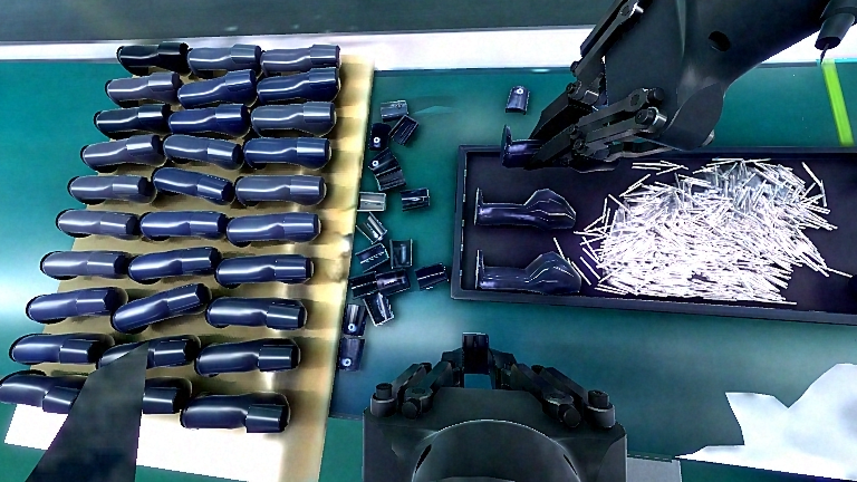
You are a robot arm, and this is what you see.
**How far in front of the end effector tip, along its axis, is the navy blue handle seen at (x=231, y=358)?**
1.7 centimetres

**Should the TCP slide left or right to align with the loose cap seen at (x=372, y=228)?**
left

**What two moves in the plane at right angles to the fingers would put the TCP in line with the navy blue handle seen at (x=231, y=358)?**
left 20.4 centimetres, down 1.8 centimetres

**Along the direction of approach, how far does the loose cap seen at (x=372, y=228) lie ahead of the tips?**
7.7 centimetres

